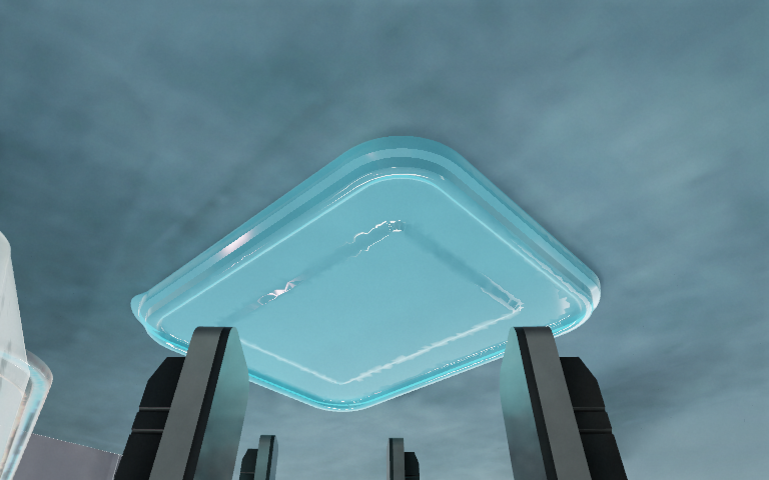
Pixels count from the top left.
Operator: Am I closer to the lid at <417, 240> or to the point at <99, 102>?
Robot: It's the lid at <417, 240>.
Operator: Within 5 centimetres, is the end effector aimed at the point at <137, 231>? Yes or no?
Robot: No
Operator: am I lined up on the point at <257, 159> to within 1.4 centimetres
Yes or no?
Robot: No
Operator: How far into the scene is the point at <137, 231>, counting from the camera (cm)?
Robot: I'd estimate 19.5 centimetres.
